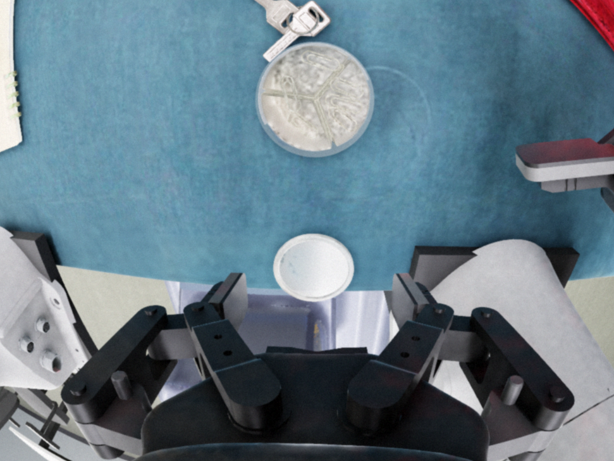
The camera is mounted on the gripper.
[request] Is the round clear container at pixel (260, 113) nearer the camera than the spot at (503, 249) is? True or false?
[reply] True
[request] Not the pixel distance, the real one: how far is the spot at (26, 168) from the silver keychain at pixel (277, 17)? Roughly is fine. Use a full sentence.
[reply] The direct distance between the spot at (26, 168) and the silver keychain at pixel (277, 17) works out to 10 inches.
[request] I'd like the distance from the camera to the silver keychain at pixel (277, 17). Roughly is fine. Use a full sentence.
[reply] Relative to the camera, the silver keychain at pixel (277, 17) sits at a depth of 6 inches.
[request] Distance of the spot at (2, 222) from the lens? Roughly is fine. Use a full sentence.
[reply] From the viewpoint of this photo, the spot at (2, 222) is 9 inches away.
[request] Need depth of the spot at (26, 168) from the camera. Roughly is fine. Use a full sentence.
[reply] In this image, the depth of the spot at (26, 168) is roughly 8 inches.
